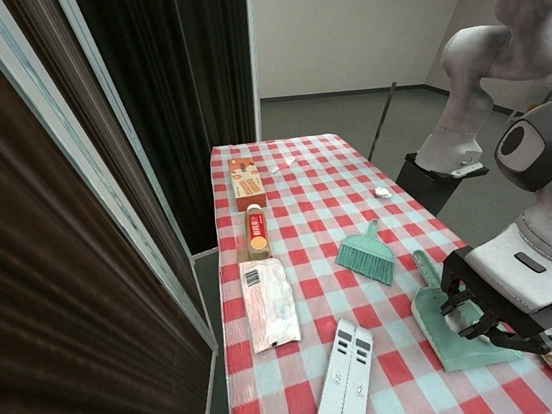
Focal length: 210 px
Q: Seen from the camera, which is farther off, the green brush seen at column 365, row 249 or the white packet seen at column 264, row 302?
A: The green brush.
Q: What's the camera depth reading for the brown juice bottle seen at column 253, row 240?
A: 48.2cm.
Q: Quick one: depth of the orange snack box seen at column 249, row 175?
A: 66.1cm.
